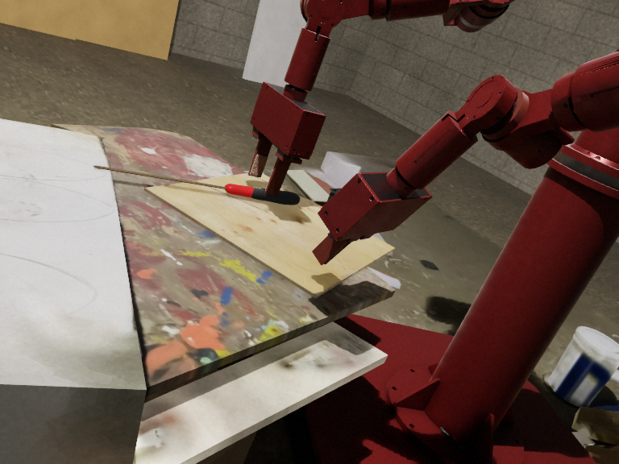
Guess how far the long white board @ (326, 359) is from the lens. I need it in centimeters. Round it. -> 69 centimeters
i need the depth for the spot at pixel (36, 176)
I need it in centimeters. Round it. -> 73 centimeters
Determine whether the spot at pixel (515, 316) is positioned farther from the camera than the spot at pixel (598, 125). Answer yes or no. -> yes
